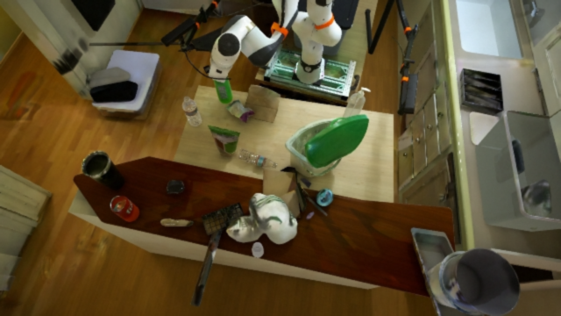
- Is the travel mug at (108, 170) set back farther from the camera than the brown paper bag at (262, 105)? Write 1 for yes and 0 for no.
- 0
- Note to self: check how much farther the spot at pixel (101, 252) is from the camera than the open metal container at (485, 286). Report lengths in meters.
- 1.12 m
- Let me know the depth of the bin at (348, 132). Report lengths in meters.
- 1.19 m
